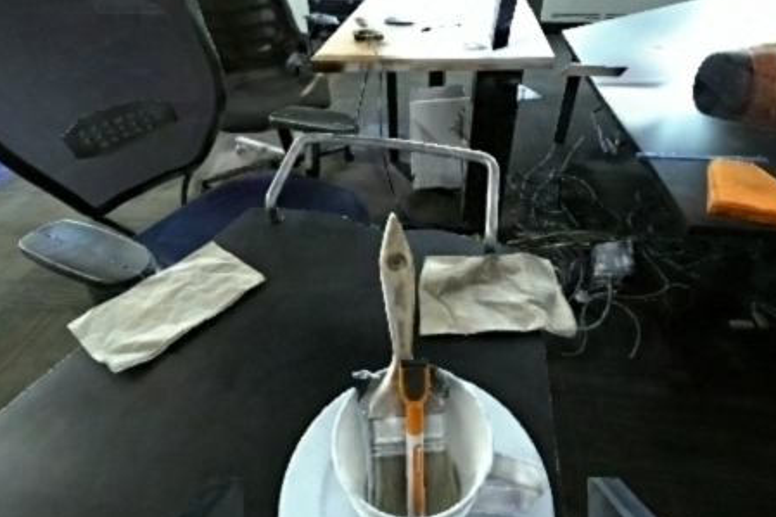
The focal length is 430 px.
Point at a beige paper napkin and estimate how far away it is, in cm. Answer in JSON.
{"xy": [531, 298], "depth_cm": 44.6}
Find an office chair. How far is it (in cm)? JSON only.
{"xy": [99, 106], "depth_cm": 91.8}
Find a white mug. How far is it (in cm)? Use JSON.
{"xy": [349, 460], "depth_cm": 27.3}
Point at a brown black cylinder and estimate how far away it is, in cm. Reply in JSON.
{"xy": [749, 92], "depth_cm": 107.2}
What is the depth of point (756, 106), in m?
1.079
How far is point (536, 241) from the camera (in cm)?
161.7
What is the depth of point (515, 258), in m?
0.488
